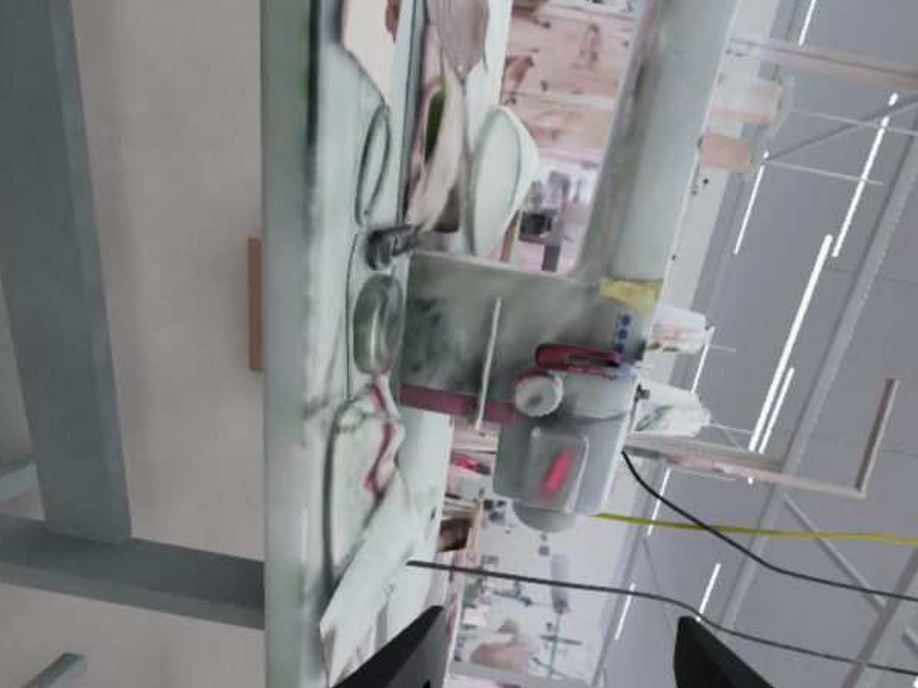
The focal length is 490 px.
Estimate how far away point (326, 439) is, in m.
0.304
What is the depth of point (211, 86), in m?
1.185
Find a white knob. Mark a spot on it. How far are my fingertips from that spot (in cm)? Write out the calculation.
Where the fingertips would meet: at (559, 632), depth ≈ 10.8 cm
White knob: at (542, 392), depth ≈ 40.7 cm
Forward = object depth - fingertip depth = 40.7 - 10.8 = 29.9 cm
Right of the fingertips ≈ 0.5 cm
Down from the fingertips ≈ -6.9 cm
Total distance = √(forward² + right² + down²) = √(29.9² + 0.5² + (-6.9)²) = 30.7 cm
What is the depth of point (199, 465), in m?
1.408
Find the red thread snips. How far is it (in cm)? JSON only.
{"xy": [548, 350], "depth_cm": 39.9}
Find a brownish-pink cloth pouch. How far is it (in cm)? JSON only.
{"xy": [438, 120], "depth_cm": 35.1}
